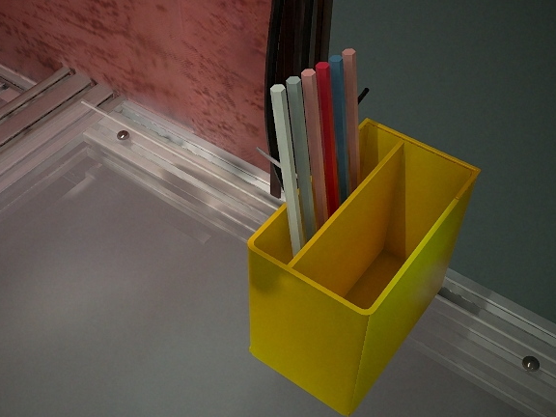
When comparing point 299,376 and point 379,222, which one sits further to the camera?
point 379,222

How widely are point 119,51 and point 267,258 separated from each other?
0.318 m

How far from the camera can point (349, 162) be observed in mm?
442

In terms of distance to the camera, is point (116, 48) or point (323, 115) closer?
point (323, 115)

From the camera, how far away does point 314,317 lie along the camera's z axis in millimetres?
382

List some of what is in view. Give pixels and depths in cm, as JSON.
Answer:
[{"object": "pen holder", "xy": [327, 339], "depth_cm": 38.9}, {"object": "pencil", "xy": [297, 131], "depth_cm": 37.2}]

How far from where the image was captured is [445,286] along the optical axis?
0.524m

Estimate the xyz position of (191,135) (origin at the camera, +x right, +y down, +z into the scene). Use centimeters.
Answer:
(-7.7, -6.5, 62.0)

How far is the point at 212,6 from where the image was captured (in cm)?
50.4

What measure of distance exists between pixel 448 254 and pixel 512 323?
0.087 m

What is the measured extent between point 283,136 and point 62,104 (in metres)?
0.363

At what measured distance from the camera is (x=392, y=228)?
0.499m

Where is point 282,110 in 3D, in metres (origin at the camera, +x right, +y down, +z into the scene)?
(0.002, -0.049, 0.349)

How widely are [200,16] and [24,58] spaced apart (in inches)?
11.48

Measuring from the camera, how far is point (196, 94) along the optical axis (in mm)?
582

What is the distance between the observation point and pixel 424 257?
1.301ft

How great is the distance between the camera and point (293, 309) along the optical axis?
39.1 cm

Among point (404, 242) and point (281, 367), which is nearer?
point (281, 367)
